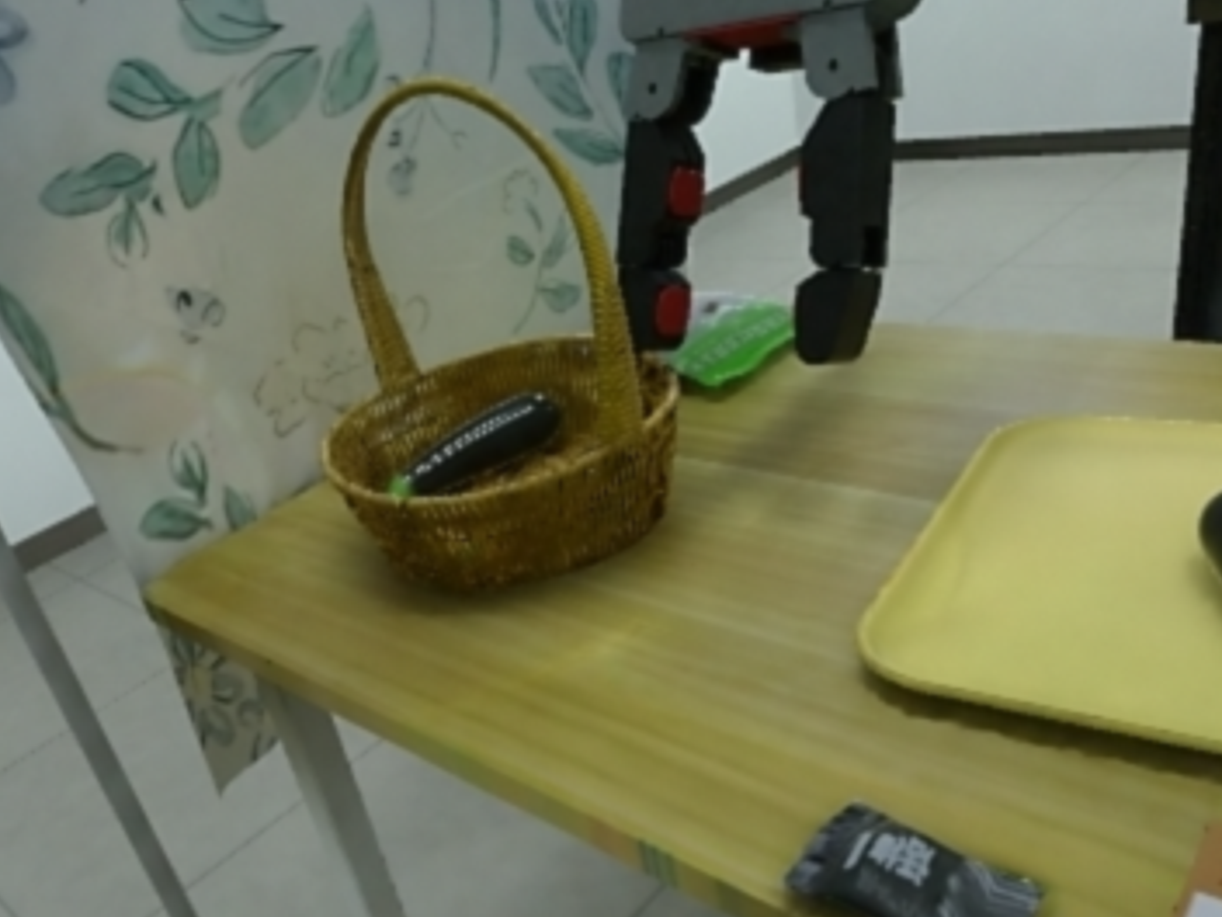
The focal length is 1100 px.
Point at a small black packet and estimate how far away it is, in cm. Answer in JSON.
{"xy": [838, 863], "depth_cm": 44.2}
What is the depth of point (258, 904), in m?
1.582
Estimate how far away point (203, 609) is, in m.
0.783
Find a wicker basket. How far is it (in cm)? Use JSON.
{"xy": [529, 488], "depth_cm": 65.0}
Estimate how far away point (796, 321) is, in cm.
63.7
